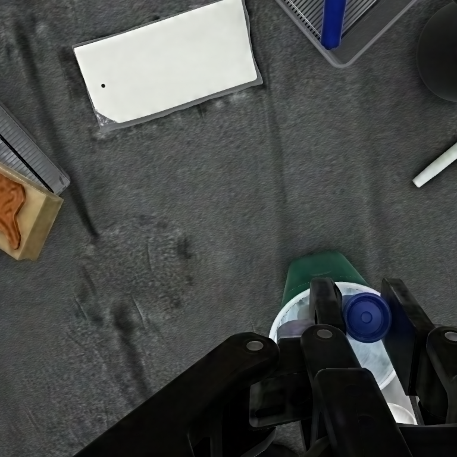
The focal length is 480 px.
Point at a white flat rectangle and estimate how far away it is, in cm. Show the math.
Pixel: (196, 47)
Edges: (86, 90), (250, 39)
Span in the image = sqrt((250 - 86)^2 + (90 - 39)^2) = 172 px
Physical span ≈ 13.8 cm
Depth = focal length * physical span / span in the image = 480 * 13.8 / 172 = 38.5 cm
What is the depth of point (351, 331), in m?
0.152
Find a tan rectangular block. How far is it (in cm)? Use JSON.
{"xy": [0, 213], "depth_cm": 35.4}
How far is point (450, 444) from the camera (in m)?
0.090
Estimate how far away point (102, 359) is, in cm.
47.9
